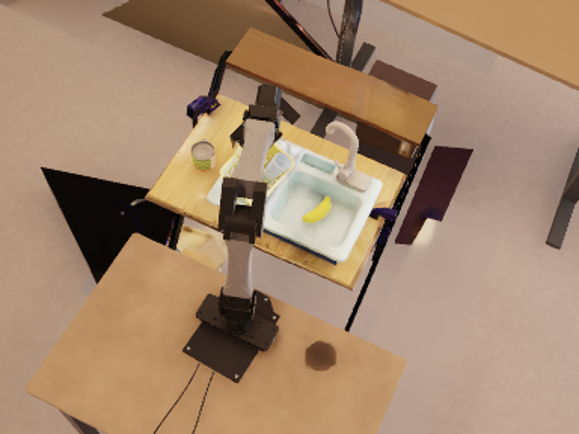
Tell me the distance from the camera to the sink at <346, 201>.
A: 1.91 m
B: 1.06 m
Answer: A: 1.91 m
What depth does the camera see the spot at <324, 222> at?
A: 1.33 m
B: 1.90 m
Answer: B: 1.90 m
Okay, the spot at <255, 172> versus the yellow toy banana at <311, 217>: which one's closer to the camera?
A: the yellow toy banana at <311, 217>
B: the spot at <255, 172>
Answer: B: the spot at <255, 172>
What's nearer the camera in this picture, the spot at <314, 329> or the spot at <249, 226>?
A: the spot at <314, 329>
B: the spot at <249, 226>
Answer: B: the spot at <249, 226>
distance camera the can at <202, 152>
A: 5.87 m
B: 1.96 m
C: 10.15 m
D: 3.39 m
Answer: B: 1.96 m
